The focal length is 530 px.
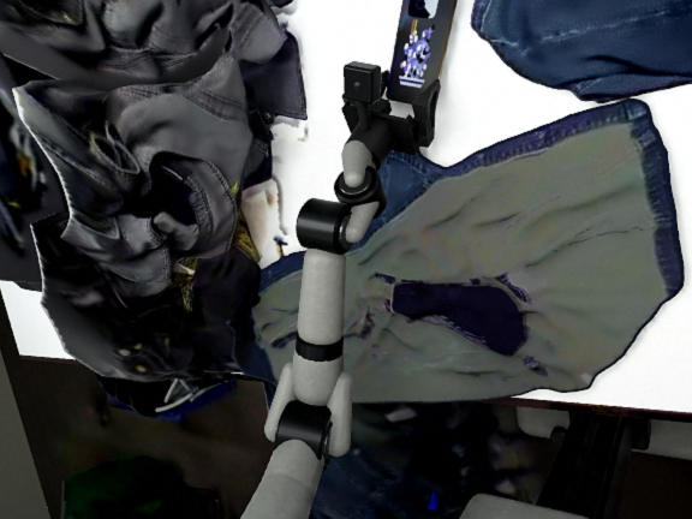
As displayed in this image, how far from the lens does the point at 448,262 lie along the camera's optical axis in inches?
30.74

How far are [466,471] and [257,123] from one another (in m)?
1.16

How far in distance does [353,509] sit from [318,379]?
83.2 centimetres

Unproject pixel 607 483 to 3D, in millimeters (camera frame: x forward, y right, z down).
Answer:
(924, 449, 386)

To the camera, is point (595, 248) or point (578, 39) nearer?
point (578, 39)

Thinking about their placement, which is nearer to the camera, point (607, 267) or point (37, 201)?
point (607, 267)

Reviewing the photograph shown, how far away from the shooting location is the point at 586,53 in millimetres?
622

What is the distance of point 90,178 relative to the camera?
0.76 m

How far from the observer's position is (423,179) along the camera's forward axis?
0.78m

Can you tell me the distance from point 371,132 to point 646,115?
31.8 cm

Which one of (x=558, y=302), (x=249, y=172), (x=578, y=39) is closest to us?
(x=578, y=39)

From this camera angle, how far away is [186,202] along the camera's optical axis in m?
0.82

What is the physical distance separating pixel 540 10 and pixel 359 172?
0.961 ft

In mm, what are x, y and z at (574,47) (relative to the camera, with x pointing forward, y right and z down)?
(627, 267, -248)

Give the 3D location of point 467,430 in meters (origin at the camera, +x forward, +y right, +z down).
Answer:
(1.573, 0.360, 0.506)

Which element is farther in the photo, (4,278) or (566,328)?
(4,278)

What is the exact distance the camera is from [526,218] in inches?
27.85

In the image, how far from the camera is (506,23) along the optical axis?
26.55 inches

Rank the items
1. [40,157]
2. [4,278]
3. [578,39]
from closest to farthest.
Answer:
[578,39]
[40,157]
[4,278]

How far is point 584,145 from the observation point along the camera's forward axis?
2.163 ft

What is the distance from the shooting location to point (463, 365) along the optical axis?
806mm

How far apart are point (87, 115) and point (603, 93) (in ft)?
2.23

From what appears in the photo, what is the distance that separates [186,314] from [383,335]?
1.351ft
